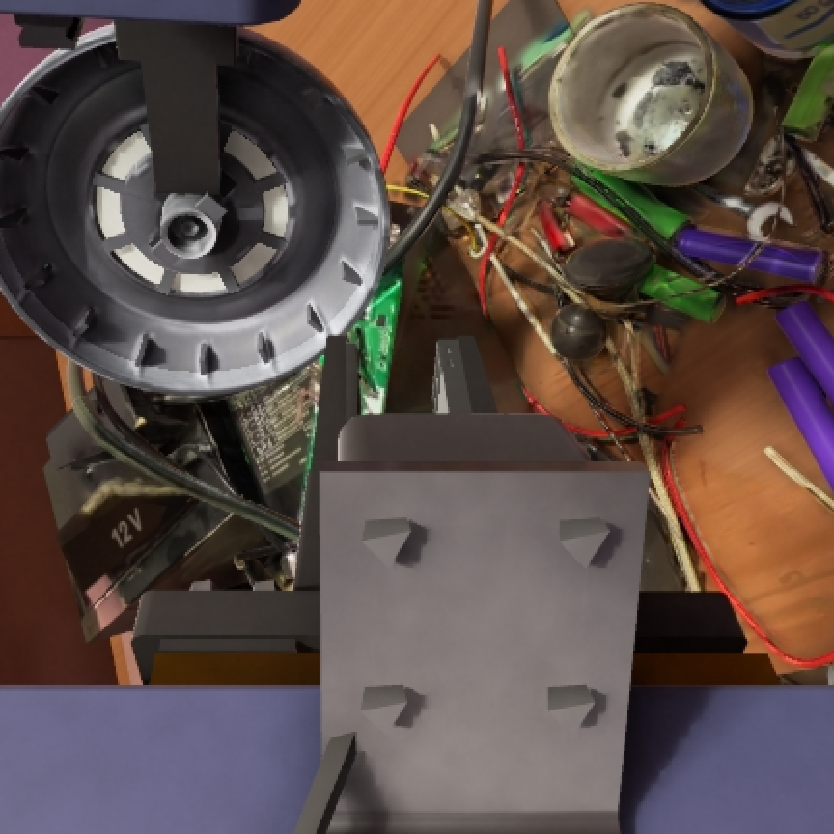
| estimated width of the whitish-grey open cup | 10.0 cm |
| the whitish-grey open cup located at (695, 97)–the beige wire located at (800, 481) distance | 20.0 cm |
